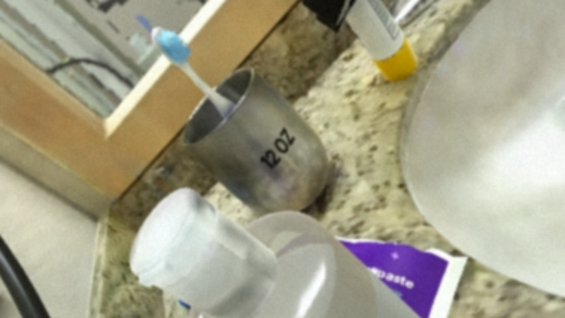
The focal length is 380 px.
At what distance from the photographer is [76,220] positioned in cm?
39.4

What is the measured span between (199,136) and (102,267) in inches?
6.26

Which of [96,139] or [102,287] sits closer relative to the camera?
[102,287]

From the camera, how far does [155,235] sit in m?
0.092

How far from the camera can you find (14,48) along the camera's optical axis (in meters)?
0.347

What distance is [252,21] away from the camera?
16.40 inches

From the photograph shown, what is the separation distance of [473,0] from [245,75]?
0.708 ft

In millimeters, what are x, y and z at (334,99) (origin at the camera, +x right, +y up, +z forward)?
(46, 57, 413)

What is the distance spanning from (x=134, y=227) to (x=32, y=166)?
138 millimetres

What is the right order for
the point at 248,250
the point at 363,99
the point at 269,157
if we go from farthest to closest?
the point at 363,99
the point at 269,157
the point at 248,250

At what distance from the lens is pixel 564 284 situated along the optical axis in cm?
27.1

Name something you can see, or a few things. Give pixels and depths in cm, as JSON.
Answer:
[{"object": "metal cup", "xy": [264, 136], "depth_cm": 27.3}, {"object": "toothbrush", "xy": [166, 47], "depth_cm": 20.6}]

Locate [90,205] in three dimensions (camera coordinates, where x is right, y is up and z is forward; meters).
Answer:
(-0.243, -0.059, 0.431)

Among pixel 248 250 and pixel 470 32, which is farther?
pixel 470 32

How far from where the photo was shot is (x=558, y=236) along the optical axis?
1.040 feet

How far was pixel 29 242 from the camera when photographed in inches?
11.87

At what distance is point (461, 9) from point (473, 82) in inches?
3.04

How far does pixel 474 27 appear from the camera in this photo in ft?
1.320
